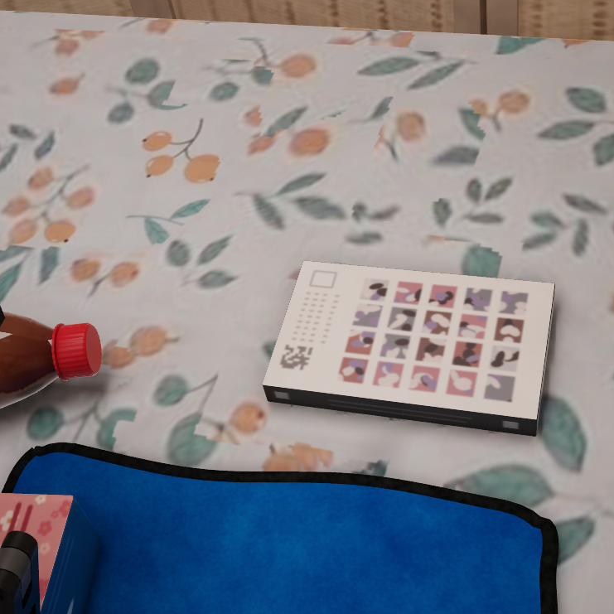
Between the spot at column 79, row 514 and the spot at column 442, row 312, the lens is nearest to the spot at column 79, row 514.
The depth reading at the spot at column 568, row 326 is 58 cm.
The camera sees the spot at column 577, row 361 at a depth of 57 cm.
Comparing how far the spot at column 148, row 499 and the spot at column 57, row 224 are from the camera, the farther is the spot at column 57, row 224.
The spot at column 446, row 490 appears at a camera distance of 52 cm.
